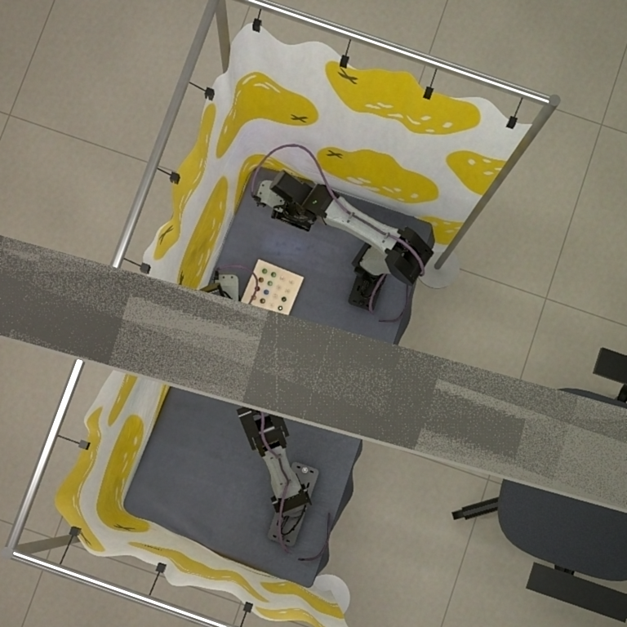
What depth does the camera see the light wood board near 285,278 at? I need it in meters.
From where the picture was taken, the light wood board near 285,278 is about 3.27 meters away.
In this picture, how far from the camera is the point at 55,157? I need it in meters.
The camera is separated from the point at 55,157 by 4.06 meters.
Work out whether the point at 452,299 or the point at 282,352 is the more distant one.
Checking the point at 452,299 against the point at 282,352, the farther from the camera turns out to be the point at 452,299.
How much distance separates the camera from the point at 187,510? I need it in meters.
The camera sees the point at 187,510 at a depth of 3.19 meters.
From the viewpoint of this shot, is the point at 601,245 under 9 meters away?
yes
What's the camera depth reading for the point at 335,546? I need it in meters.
In this image, the depth of the point at 335,546 is roughly 3.92 meters.
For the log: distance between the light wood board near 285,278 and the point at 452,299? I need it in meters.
The straight-line distance between the light wood board near 285,278 and the point at 452,299 is 0.92 meters.
